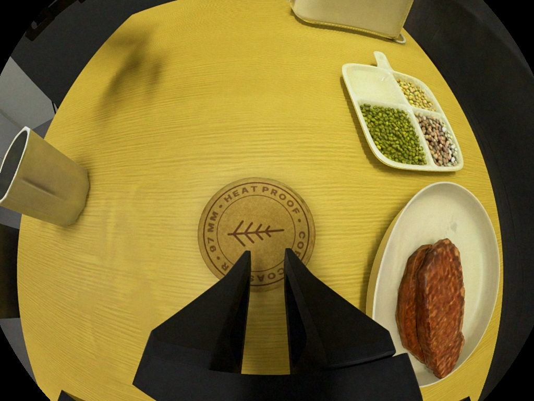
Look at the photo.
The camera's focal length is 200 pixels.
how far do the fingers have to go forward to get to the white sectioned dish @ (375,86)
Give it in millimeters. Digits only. 181
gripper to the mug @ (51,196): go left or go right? left
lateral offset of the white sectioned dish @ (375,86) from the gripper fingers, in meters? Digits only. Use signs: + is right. 0.145
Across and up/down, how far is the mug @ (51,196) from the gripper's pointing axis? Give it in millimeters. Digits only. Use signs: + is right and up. -216, 29
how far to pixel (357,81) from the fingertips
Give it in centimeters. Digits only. 25.1
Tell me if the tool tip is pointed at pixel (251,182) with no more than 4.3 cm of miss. Yes
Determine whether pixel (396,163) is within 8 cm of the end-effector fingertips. No
